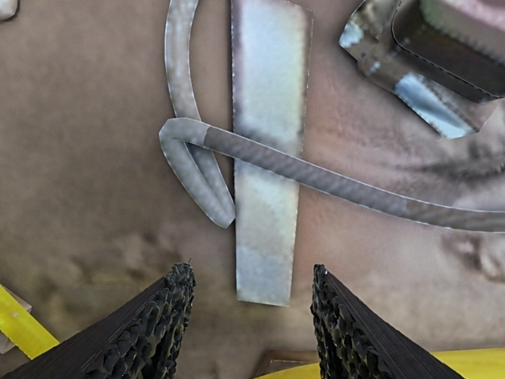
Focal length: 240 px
Determine whether the gripper is lined up with the narrow offcut near (268, 44) to a tolerance of 5 cm. Write 1 for yes and 0 for no. 0
how far is the spot at pixel (12, 286) away from the gripper tips Roughly 12.1 cm.
For the spot at pixel (260, 234), what's the left/right correction for the gripper? That's 0.3 cm to the right.
How far in front of the tool tip does the narrow offcut near (268, 44) sit along the approach axis, ignoring sideways offset? Roughly 4.5 cm ahead of the tips.
